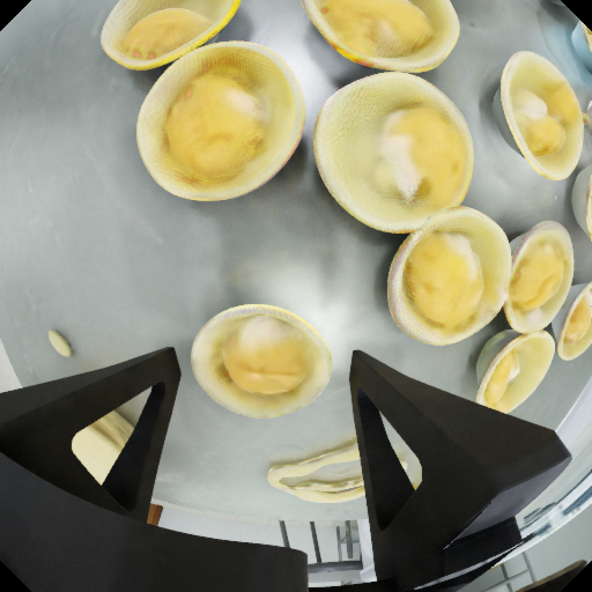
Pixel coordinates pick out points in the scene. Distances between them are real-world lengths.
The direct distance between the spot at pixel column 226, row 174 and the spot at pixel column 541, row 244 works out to 13 centimetres.
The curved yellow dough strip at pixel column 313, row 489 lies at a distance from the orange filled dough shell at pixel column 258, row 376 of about 13 centimetres.
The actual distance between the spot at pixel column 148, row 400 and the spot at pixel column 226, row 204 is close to 8 centimetres.
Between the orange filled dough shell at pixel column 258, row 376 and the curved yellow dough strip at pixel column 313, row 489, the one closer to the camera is the orange filled dough shell.
